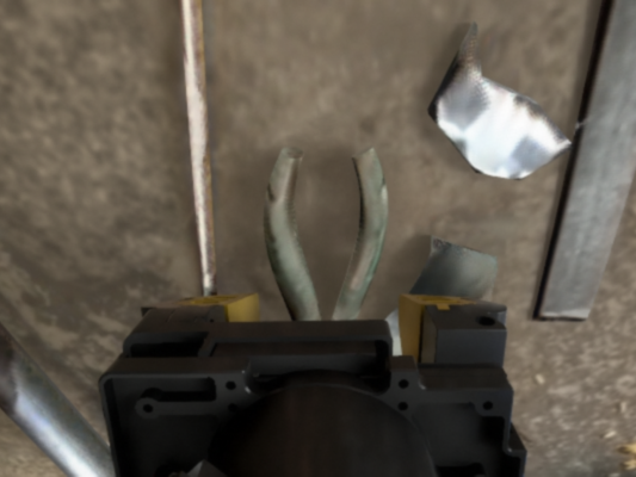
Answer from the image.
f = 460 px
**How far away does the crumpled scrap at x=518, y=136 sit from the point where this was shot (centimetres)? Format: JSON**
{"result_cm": 18}

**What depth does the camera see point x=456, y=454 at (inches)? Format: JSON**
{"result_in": 5}

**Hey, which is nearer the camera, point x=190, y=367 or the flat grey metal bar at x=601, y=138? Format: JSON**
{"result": "point x=190, y=367"}

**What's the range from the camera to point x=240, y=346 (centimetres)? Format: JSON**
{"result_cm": 12}

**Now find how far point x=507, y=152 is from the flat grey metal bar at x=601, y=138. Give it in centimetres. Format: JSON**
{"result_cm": 4}

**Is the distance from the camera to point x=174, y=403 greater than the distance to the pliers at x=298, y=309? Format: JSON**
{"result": false}

